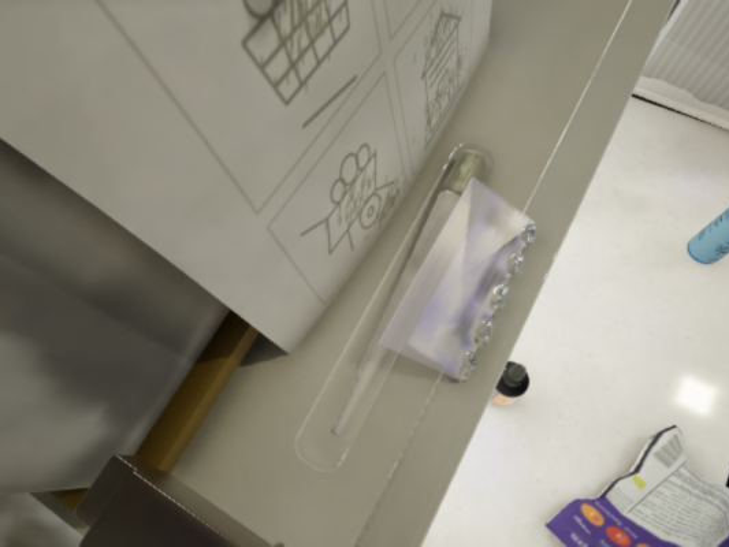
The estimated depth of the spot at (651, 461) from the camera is 60.8 centimetres.
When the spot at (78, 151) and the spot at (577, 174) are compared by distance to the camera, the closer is the spot at (78, 151).
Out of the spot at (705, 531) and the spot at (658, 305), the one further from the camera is the spot at (658, 305).
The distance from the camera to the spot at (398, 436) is 17.0 centimetres.
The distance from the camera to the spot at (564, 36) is 23.2 centimetres.
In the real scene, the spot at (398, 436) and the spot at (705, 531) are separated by 60.7 centimetres, point to point.
